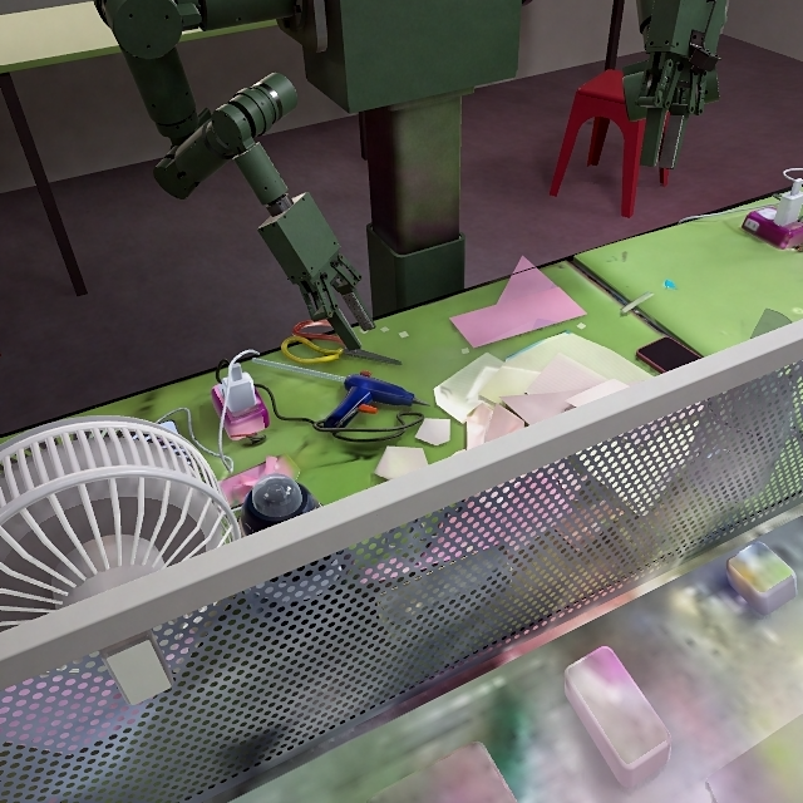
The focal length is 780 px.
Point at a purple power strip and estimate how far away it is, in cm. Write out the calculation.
Location: (255, 415)
Edges: (226, 430), (267, 409)
Span in pixels = sqrt((267 - 226)^2 + (430 - 409)^2) = 46 px
Real span ≈ 6.3 cm
Depth = focal length * real span / span in pixels = 780 * 6.3 / 46 = 106.8 cm
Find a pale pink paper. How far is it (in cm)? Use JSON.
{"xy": [557, 382], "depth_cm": 112.9}
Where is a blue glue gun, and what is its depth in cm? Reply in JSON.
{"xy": [359, 388], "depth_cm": 112.0}
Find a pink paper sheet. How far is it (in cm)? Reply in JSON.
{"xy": [543, 303], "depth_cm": 130.5}
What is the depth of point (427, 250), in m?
1.393
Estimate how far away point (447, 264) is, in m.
1.431
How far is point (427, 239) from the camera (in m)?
1.388
